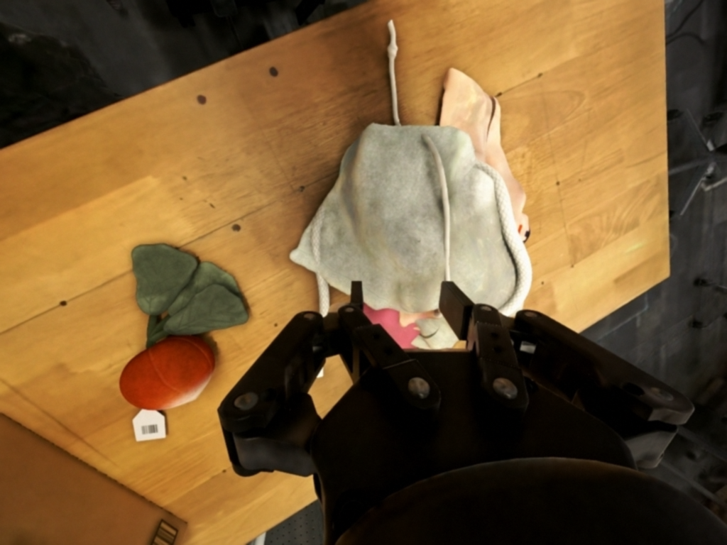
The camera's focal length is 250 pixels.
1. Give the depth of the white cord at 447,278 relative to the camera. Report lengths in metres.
0.260 metres
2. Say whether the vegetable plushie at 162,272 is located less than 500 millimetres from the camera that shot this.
yes
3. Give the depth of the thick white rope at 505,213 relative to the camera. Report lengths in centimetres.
25.8 centimetres
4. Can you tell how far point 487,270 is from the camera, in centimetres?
27.4 centimetres
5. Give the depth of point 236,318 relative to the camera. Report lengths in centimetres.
29.8 centimetres
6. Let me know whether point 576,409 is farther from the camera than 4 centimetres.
yes
